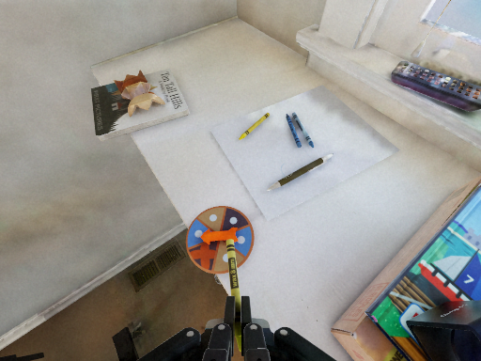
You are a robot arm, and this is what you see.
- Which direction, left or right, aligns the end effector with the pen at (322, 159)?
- Easy: right.
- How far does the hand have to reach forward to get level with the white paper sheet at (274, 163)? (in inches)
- 7.3 inches more.
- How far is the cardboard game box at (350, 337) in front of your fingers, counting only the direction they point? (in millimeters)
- Approximately 25 millimeters.
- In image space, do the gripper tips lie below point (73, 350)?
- No.
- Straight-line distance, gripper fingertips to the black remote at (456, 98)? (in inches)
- About 16.7 inches.
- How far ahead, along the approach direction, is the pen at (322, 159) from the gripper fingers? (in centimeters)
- Estimated 17.5 centimeters.
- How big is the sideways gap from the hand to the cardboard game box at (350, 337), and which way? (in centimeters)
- Roughly 10.7 centimeters right for the cardboard game box at (350, 337).
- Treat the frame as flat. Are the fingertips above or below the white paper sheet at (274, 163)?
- The fingertips appear below the white paper sheet at (274, 163) in the frame.
